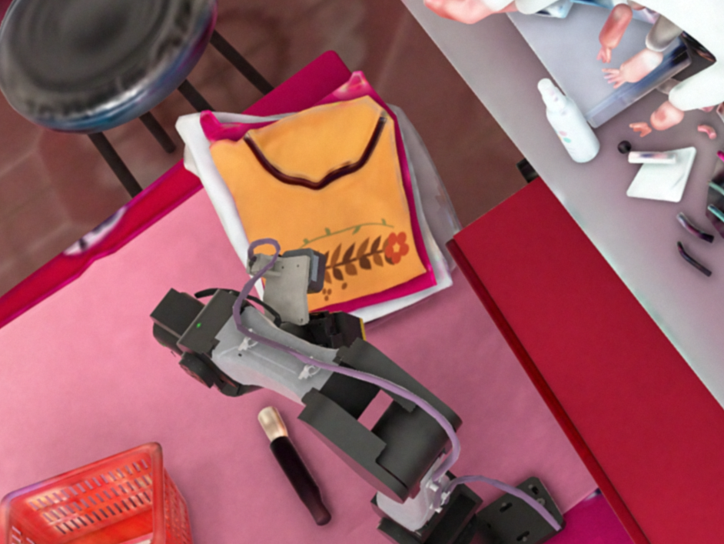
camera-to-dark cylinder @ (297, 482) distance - 2.63 metres
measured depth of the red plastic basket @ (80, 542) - 2.74 metres
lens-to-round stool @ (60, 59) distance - 3.32 metres
